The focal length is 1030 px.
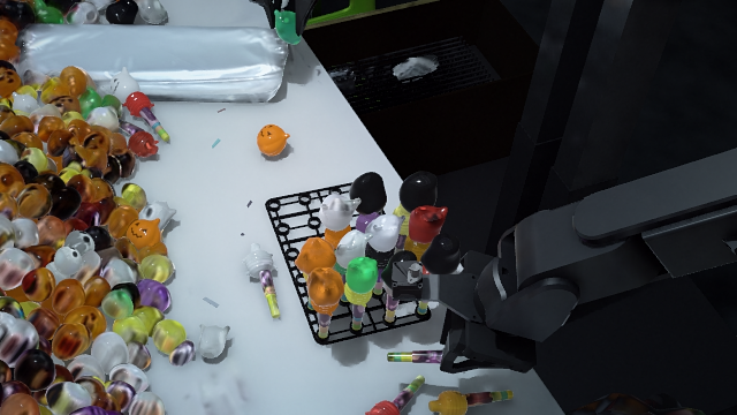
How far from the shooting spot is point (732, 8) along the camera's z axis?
2.744 m

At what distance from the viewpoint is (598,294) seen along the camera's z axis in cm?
82.0

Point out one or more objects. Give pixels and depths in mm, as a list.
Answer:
- grey-white flat scrap (416, 67): 1810 mm

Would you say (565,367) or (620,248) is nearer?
(620,248)

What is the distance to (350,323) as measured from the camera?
3.443 ft

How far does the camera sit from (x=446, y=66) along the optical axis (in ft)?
6.054

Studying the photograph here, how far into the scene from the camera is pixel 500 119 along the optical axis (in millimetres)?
1869

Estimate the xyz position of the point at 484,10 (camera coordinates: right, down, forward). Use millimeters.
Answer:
(224, -380, 2004)

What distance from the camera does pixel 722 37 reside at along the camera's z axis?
265.6 cm

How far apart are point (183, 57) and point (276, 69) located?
0.391 feet

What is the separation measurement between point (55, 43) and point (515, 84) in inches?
33.09

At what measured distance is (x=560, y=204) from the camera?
1.441 metres

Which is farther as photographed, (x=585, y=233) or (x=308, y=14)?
(x=308, y=14)

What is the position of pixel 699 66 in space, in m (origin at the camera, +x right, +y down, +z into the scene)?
(0.822, -0.350, 2.570)

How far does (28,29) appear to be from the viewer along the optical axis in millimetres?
1280

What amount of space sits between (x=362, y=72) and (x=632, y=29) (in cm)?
69.9

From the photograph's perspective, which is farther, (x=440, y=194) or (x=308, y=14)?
(x=440, y=194)

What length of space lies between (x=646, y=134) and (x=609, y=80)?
46.14 inches
